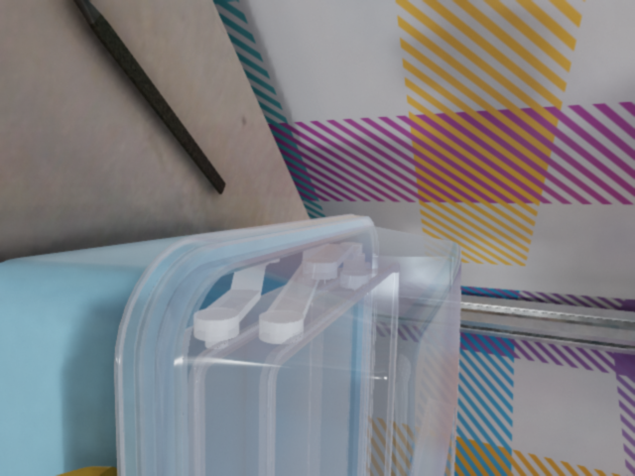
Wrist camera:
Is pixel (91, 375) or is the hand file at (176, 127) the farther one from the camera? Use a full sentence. Of the pair pixel (91, 375) and the hand file at (176, 127), the one farther out is the hand file at (176, 127).
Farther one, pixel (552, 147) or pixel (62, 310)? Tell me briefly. For pixel (552, 147) versus pixel (62, 310), the deeper object is pixel (552, 147).
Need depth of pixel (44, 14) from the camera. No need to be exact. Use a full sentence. In this image, the depth of pixel (44, 14) is roughly 12 cm.
